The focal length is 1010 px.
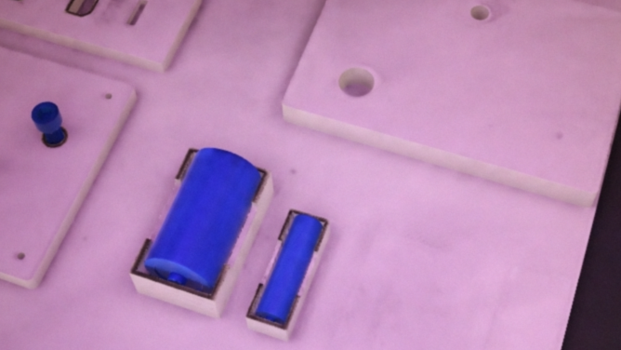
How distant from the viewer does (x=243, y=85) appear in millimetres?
499

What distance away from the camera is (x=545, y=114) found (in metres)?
0.469

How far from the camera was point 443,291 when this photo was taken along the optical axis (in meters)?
0.441

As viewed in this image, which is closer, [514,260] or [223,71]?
[514,260]

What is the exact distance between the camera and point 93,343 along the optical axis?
0.434 metres

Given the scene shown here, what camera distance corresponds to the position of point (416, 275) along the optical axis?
445 mm

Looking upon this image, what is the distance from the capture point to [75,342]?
1.426ft

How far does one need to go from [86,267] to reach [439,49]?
0.641ft

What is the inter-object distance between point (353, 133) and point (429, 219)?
2.15 inches

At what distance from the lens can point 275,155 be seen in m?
0.478

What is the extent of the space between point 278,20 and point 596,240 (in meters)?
0.191

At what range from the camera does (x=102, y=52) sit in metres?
0.507

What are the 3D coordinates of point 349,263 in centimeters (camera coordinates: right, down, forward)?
(1.7, 3.9, 44.9)

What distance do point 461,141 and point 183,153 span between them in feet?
0.429

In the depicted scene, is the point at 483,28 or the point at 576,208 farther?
the point at 483,28

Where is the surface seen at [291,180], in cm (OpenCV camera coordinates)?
(-0.9, 0.2, 47.2)

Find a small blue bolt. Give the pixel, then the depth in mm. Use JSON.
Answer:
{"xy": [48, 110], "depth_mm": 465}

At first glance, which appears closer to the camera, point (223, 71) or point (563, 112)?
point (563, 112)
